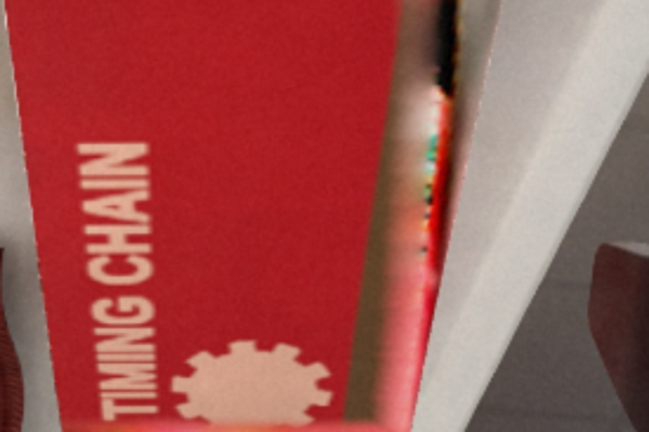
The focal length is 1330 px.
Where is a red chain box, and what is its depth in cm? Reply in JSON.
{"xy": [307, 173], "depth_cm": 17.4}
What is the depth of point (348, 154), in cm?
17.2
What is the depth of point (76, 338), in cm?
20.1
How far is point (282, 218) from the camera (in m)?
0.181
